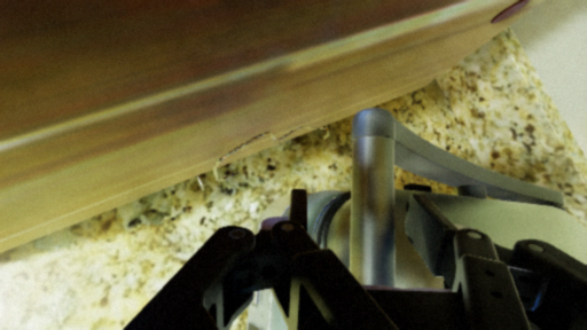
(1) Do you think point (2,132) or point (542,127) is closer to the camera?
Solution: point (2,132)
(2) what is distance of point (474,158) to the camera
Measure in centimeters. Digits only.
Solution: 41.9
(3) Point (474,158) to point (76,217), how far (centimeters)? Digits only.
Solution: 43.6
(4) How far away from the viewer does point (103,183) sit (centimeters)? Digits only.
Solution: 20.5
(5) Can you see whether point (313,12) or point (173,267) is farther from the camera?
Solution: point (173,267)
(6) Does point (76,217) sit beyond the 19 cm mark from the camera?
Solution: Yes.
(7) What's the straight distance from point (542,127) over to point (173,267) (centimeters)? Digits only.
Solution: 39.2
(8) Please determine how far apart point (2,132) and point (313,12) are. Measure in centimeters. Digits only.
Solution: 11.2
